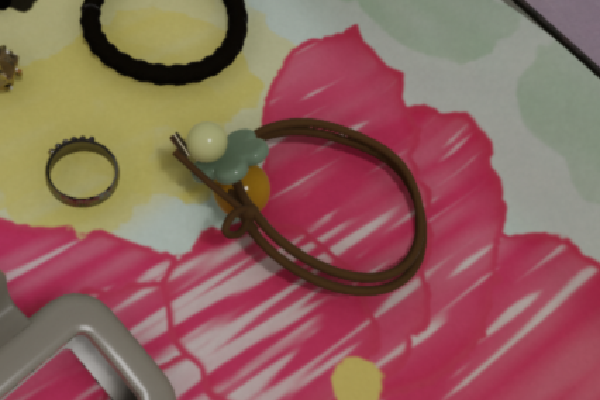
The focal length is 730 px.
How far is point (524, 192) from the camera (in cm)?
21.9
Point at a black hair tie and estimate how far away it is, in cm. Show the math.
Position in the image: (120, 62)
Opposite edges: (83, 2), (246, 34)
Apparent size = sqrt((246 - 83)**2 + (34 - 2)**2) = 166 px
True size ~ 5.5 cm
Distance from the camera = focal length * true size / apparent size = 730 * 5.5 / 166 = 24.2 cm
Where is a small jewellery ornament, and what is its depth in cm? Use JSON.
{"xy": [0, 57], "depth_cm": 21.7}
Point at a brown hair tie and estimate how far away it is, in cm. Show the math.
Position in the image: (240, 168)
Opposite edges: (187, 133), (425, 252)
Apparent size = sqrt((425 - 187)**2 + (252 - 133)**2) = 266 px
True size ~ 7.7 cm
Distance from the camera = focal length * true size / apparent size = 730 * 7.7 / 266 = 21.1 cm
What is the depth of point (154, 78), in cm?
22.9
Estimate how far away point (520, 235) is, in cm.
21.8
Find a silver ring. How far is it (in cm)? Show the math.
Position in the image: (89, 142)
Opposite edges: (45, 171), (119, 171)
Apparent size = 119 - 45 = 74 px
True size ~ 2.1 cm
Distance from the camera = focal length * true size / apparent size = 730 * 2.1 / 74 = 20.7 cm
